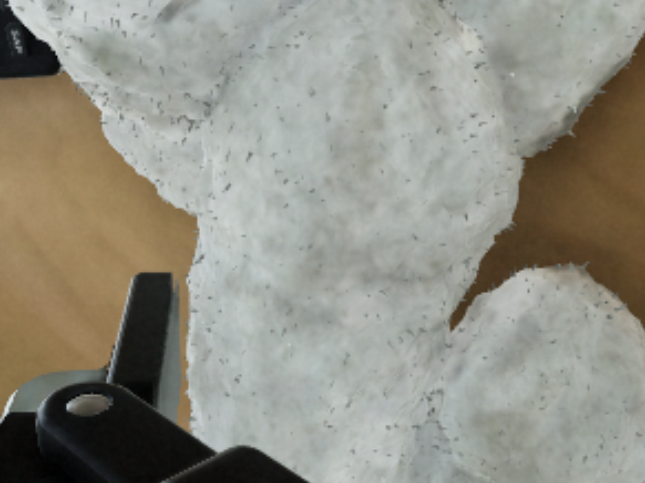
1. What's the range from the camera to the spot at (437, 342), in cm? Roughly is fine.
About 18 cm
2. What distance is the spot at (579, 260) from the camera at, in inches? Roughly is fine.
About 8 in
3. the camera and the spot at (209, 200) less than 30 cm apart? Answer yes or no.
Yes
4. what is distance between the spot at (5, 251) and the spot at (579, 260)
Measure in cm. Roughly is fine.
About 16 cm
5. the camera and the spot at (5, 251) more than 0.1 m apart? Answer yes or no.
Yes
